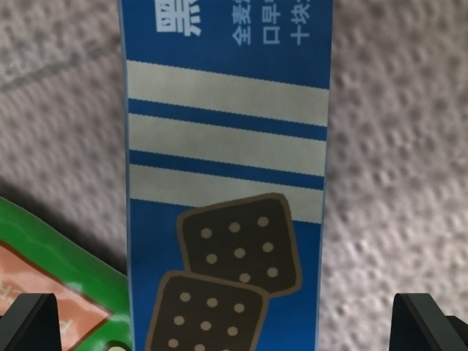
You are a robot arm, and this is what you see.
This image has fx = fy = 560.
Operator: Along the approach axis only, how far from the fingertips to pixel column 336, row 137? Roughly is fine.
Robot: 6 centimetres
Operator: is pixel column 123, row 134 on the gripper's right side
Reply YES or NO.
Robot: NO
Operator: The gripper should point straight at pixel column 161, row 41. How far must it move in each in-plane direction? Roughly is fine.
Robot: 1 centimetre left / 6 centimetres up
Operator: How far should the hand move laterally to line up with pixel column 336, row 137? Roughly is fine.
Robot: 4 centimetres right
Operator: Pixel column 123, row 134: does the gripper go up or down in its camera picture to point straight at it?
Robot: Up
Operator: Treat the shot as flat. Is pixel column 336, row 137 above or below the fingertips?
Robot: Above
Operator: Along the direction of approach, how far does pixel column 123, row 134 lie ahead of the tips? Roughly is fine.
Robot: 7 centimetres
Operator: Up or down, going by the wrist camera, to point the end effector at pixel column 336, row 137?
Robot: Up
